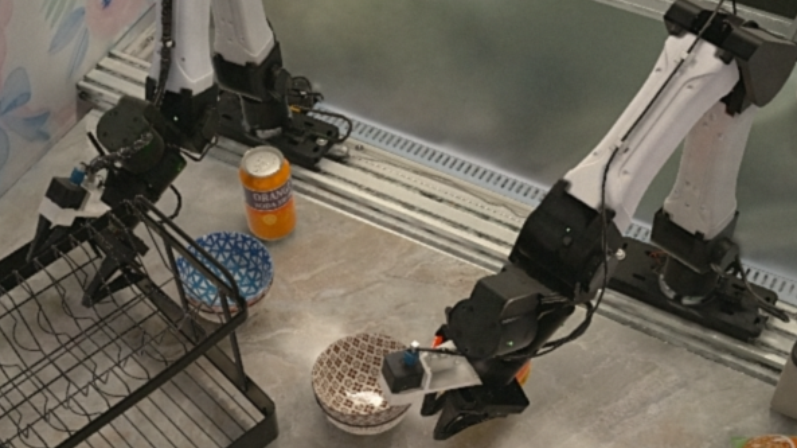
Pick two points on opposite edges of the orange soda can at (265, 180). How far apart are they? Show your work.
Actual size ≈ 12.3 cm
Opposite edges: (260, 146), (274, 240)
Apparent size = √((274 − 260)² + (240 − 146)²) = 95 px
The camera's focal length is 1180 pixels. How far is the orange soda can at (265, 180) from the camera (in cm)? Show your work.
Depth = focal length × actual size / apparent size = 1180 × 12.3 / 95 = 152.8 cm
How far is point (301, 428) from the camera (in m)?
1.36
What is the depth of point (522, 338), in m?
1.05
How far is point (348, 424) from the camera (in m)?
1.29
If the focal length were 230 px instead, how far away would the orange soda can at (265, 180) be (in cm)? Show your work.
Depth = focal length × actual size / apparent size = 230 × 12.3 / 95 = 29.8 cm
